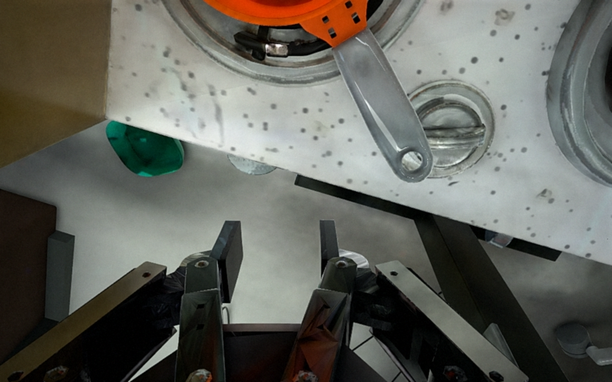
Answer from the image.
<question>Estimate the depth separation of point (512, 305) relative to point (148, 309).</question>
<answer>38.9 cm</answer>
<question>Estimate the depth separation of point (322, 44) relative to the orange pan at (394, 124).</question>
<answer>2.4 cm</answer>
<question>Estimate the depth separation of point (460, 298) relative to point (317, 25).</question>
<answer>40.1 cm</answer>
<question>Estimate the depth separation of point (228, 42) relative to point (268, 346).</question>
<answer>7.6 cm</answer>
